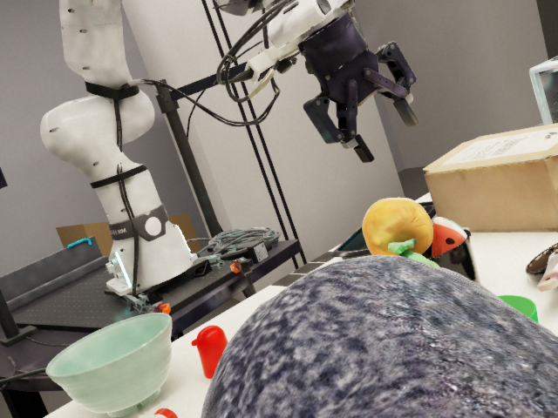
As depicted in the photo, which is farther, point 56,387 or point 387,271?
point 56,387

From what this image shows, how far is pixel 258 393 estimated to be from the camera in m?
0.402

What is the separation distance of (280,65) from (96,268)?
1237 mm

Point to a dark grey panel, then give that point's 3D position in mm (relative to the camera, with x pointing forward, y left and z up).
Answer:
(15, 288), at (1745, 712, -215)

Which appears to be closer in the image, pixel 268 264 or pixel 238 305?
pixel 238 305

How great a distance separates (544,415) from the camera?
0.277m

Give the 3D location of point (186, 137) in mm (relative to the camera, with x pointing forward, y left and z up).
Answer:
(1533, 220, 171)

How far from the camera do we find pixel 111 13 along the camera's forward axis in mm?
1164

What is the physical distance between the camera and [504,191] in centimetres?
97.1

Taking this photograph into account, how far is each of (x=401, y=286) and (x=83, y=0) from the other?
3.054 ft

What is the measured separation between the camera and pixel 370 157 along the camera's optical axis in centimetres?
78.3

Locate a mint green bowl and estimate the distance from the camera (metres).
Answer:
[135, 352], 0.768 metres

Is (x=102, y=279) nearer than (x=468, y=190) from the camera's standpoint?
No

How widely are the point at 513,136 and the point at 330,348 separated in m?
0.802

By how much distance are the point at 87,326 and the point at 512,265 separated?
0.787 m

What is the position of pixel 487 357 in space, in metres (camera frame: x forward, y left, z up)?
(0.326, -0.105, -0.075)

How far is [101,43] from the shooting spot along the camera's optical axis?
1.169m

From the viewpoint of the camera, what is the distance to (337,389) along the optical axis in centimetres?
35.3

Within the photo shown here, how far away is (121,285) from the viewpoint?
1.329 meters
